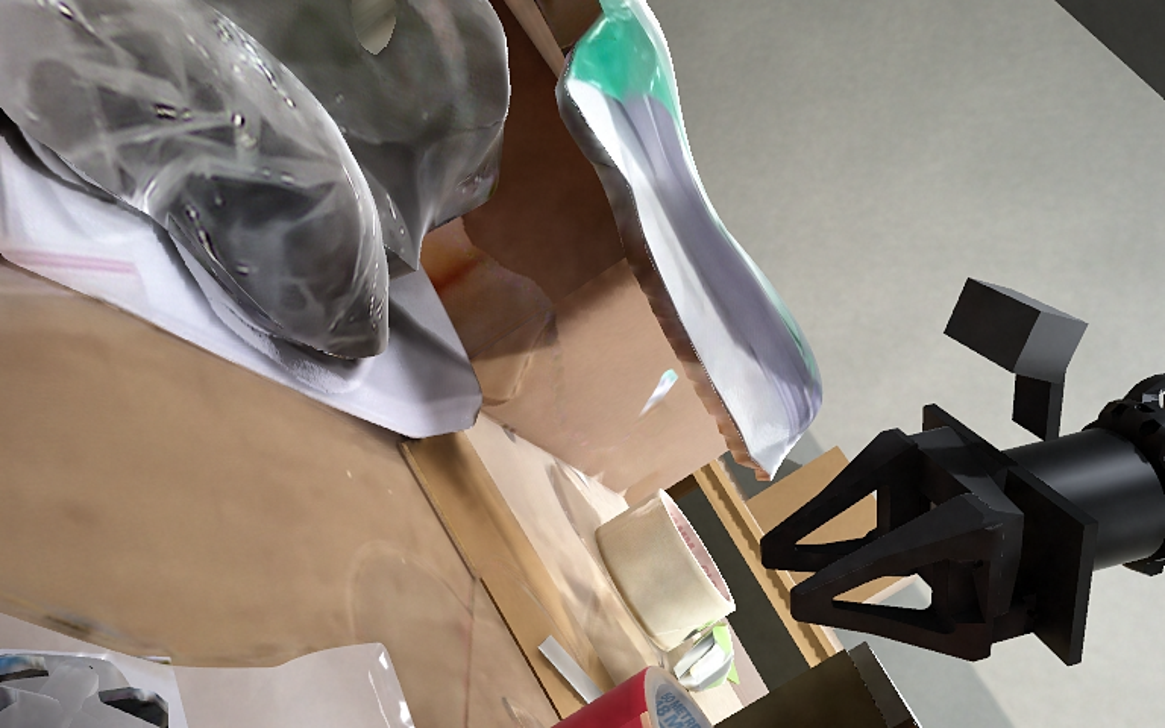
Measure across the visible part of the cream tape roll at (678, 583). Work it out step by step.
Real size ≈ 8.7 cm
Edges: (625, 511), (700, 632)
Size in the image = √((700 - 625)² + (632 - 511)²) = 142 px
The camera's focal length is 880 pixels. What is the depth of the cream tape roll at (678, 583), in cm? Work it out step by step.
Depth = focal length · real size / size in the image = 880 · 8.7 / 142 = 53.9 cm
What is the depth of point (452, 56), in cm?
30.0
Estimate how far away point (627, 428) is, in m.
0.628
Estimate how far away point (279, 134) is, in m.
0.243
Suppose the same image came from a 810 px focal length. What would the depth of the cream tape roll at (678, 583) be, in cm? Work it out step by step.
Depth = focal length · real size / size in the image = 810 · 8.7 / 142 = 49.6 cm
